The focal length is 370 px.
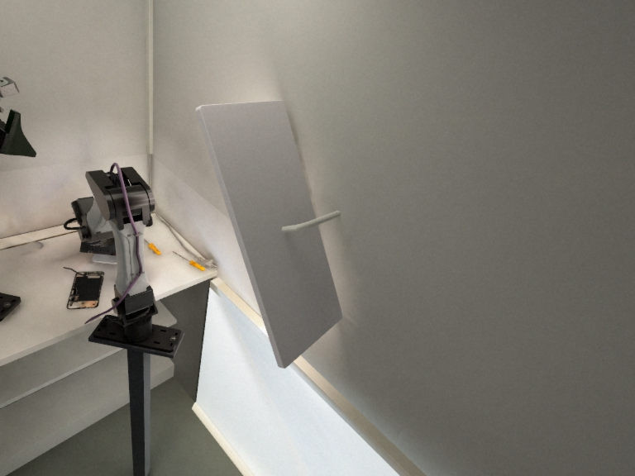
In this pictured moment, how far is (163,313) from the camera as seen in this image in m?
1.538

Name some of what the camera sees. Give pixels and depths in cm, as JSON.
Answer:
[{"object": "black phone display", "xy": [83, 285], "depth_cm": 104.9}]

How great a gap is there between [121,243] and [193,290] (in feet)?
1.977

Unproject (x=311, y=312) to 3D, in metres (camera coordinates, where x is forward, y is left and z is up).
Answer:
(0.829, 0.014, -0.169)

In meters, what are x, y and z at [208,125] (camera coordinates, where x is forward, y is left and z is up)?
(0.659, 0.195, 0.202)

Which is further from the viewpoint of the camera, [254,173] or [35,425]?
[35,425]

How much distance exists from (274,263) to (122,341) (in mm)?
476

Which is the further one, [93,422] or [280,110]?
[93,422]

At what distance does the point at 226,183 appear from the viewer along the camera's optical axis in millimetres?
679

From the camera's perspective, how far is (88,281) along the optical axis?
1.065m

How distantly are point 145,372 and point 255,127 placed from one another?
74.9 cm

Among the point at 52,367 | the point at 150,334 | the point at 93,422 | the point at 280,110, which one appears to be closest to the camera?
the point at 280,110

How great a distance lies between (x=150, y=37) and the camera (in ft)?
3.611

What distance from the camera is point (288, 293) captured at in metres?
0.778

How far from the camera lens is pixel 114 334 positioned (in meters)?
0.928

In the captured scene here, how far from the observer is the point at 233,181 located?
69.1 centimetres

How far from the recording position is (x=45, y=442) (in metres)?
1.344

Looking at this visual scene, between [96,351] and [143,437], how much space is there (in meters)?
0.360
